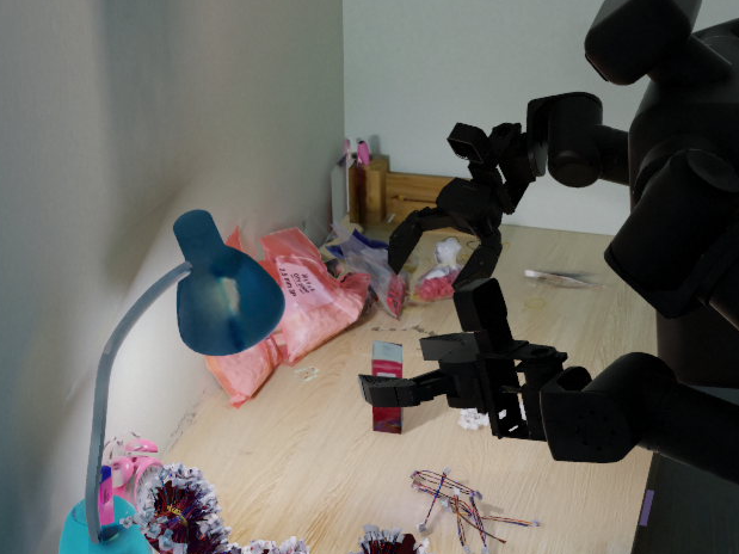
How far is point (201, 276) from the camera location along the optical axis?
1715 millimetres

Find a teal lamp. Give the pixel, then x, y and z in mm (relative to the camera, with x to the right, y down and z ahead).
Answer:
(247,303), at (-133, 29, 1728)

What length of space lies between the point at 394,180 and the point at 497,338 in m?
0.996

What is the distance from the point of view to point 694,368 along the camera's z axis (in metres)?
1.847

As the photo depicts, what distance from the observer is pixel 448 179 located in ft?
8.643

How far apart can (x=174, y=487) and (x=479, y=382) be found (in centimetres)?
35.0

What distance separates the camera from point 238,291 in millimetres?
1721

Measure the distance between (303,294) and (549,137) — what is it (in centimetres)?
41.4

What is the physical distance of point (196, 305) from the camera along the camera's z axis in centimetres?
172.5

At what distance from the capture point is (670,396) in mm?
1581

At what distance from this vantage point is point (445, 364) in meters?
1.725

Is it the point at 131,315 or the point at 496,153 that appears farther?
the point at 496,153

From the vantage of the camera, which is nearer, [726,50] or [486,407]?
[486,407]

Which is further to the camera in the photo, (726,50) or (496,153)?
(496,153)

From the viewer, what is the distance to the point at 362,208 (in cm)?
265.5

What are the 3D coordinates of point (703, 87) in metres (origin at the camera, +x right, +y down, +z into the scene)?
(0.363, -0.206, 1.735)

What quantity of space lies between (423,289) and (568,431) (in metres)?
0.814

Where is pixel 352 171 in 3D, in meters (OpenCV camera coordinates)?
(-0.028, -0.175, 2.630)
